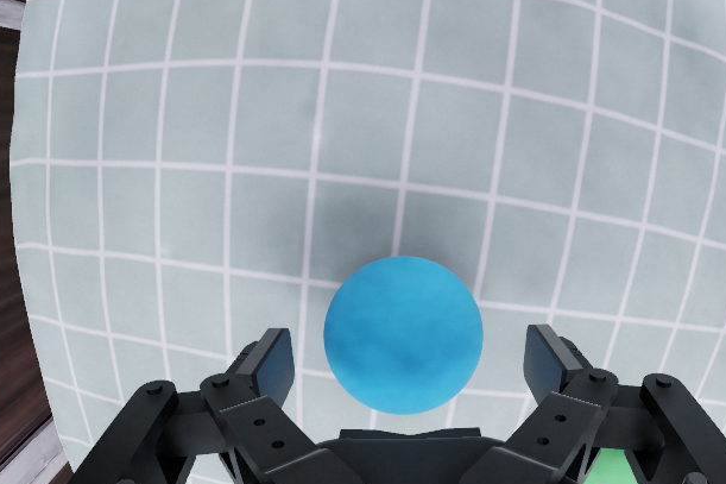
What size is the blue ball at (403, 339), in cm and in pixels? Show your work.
Actual size ≈ 5.6 cm
Opposite edges: (403, 255), (403, 415)
Apparent size = 415 - 255 = 160 px
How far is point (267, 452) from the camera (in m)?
0.070
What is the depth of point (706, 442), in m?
0.069
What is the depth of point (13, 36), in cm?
28.5
